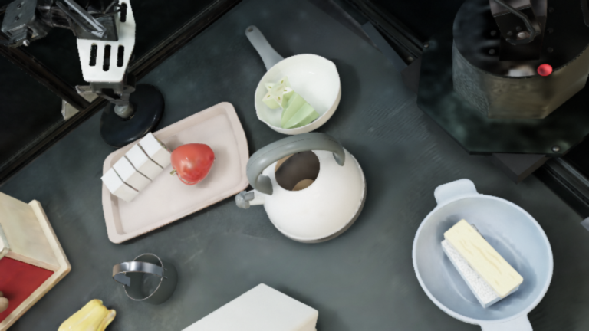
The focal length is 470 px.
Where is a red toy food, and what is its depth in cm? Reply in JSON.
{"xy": [196, 161], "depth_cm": 59.7}
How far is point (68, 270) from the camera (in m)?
0.644
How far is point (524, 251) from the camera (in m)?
0.456
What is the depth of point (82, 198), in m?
0.699
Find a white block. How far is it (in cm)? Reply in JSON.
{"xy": [121, 190], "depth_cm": 63.8}
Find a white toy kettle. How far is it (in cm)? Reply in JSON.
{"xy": [321, 203], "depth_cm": 50.0}
